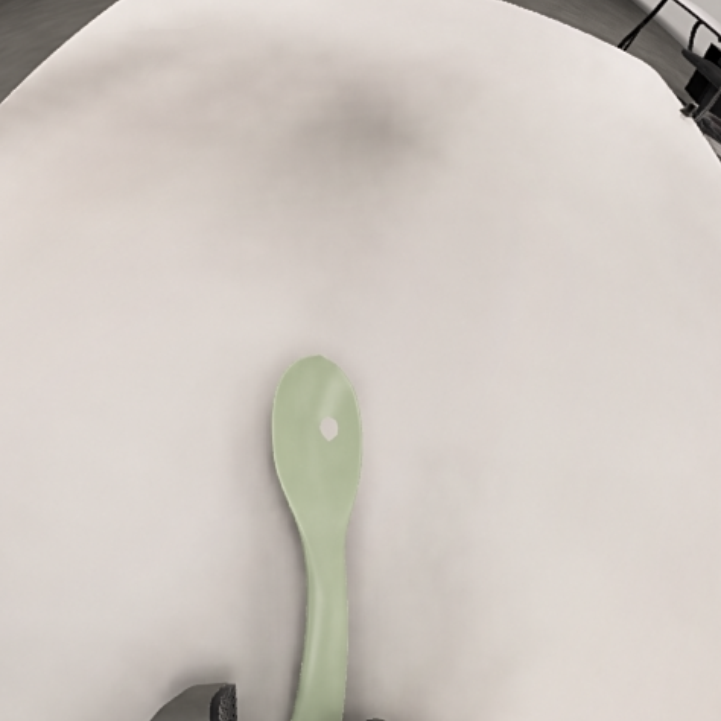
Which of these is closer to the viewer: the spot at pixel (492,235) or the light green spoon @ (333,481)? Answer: The light green spoon @ (333,481)
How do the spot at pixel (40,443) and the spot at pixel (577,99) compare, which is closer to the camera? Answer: The spot at pixel (40,443)
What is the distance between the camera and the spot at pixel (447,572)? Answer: 159 millimetres
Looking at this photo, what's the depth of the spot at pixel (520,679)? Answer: 143 millimetres
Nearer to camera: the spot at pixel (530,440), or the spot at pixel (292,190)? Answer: The spot at pixel (530,440)
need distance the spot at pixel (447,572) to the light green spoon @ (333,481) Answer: 56 millimetres
